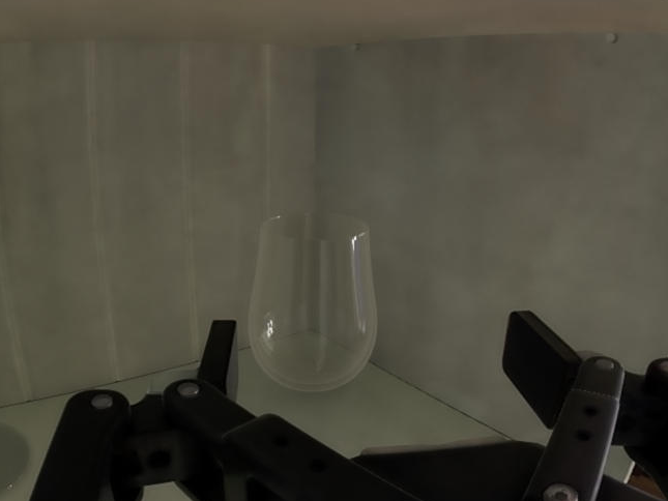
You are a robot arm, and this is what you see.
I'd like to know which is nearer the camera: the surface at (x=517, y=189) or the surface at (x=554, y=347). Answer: The surface at (x=554, y=347).
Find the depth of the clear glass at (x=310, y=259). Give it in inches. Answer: 12.2 inches.
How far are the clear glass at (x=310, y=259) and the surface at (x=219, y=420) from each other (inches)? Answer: 8.5 inches.
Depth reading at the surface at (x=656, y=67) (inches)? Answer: 7.8 inches.
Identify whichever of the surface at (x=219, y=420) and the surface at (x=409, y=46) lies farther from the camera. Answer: The surface at (x=409, y=46).
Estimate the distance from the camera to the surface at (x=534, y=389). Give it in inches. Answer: 5.6 inches.
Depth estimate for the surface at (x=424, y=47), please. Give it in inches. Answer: 11.9 inches.
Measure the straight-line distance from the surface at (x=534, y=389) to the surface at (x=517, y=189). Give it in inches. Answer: 6.1 inches.
